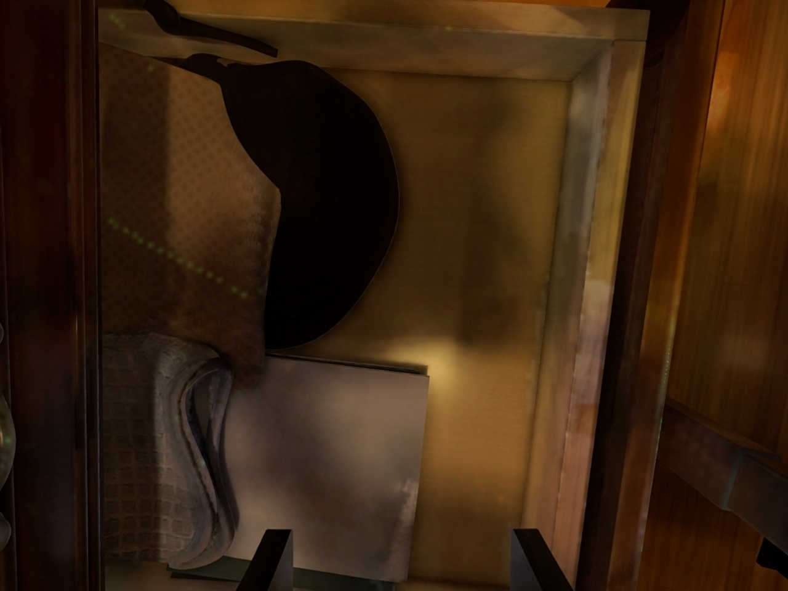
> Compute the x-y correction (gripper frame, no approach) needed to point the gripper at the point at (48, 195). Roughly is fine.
15 cm left and 12 cm up
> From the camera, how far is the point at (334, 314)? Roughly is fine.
around 33 cm
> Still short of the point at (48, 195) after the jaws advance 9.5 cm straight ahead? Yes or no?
no
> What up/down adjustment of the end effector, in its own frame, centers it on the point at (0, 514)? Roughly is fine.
1 cm down
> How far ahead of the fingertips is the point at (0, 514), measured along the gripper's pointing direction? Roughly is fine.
around 4 cm
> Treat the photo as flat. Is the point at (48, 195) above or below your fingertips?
above
